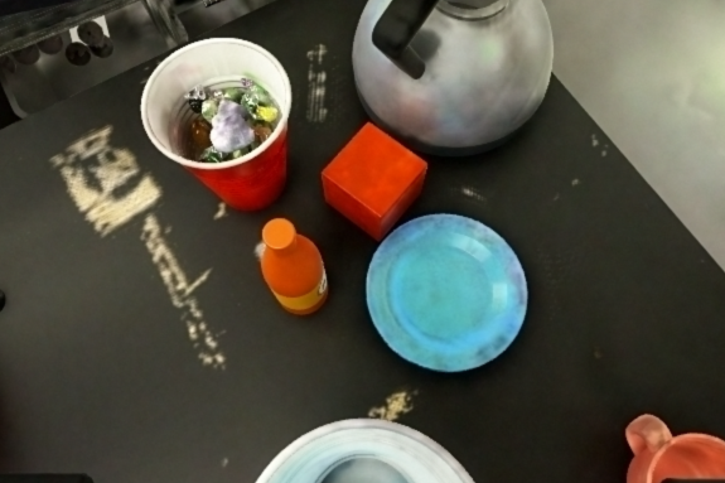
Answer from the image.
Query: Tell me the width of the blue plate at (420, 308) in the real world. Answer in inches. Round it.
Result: Maybe 4 in.
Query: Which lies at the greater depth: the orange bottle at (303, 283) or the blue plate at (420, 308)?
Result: Farther: the blue plate
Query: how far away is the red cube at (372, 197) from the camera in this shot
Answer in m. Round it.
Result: About 0.32 m.
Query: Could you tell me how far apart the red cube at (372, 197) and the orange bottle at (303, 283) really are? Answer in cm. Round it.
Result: Close to 7 cm.
